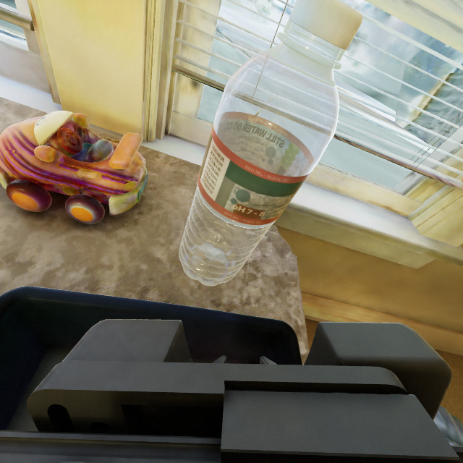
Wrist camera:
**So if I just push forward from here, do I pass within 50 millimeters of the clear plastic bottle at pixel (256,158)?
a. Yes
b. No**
b.

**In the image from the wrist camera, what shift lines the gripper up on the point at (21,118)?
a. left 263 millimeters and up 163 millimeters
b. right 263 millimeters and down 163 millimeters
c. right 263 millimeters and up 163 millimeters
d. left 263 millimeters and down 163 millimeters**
a.

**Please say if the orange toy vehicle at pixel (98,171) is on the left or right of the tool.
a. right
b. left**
b.

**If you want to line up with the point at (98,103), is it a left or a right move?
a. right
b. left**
b.

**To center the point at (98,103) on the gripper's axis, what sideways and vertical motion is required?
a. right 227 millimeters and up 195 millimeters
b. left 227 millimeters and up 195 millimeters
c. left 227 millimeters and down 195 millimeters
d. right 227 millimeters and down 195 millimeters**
b.

